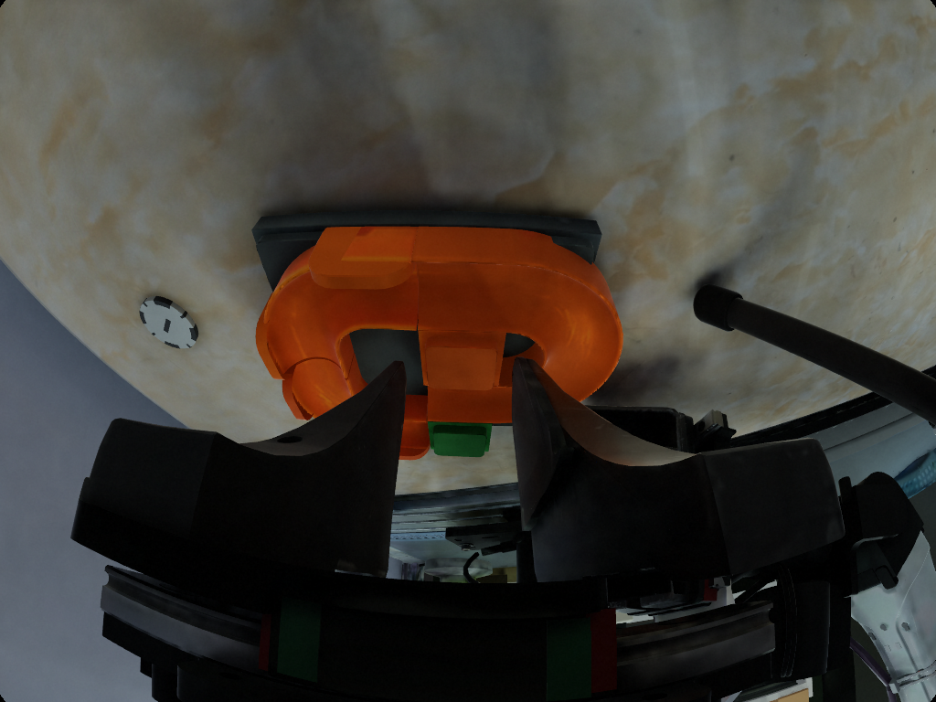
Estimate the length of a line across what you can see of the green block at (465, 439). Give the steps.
Actual size: about 3.1 cm
Endpoints: (429, 438), (489, 440)
Size in the image = sqrt((489 - 429)^2 + (440 - 438)^2) = 60 px
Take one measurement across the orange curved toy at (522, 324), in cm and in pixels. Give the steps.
Actual size: about 7.4 cm
Endpoints: (417, 324), (621, 324)
Size in the image = 621 - 417 = 204 px
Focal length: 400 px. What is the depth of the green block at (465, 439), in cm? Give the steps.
Distance = focal length * actual size / size in the image = 400 * 3.1 / 60 = 20.7 cm
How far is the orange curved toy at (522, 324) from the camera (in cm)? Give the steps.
Distance = focal length * actual size / size in the image = 400 * 7.4 / 204 = 14.5 cm
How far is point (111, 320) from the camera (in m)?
0.181
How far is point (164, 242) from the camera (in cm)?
14.2
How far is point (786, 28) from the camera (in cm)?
6.9
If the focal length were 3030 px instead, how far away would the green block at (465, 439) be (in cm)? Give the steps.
Distance = focal length * actual size / size in the image = 3030 * 3.1 / 60 = 156.6 cm
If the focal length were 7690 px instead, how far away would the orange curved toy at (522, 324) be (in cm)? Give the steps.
Distance = focal length * actual size / size in the image = 7690 * 7.4 / 204 = 279.0 cm
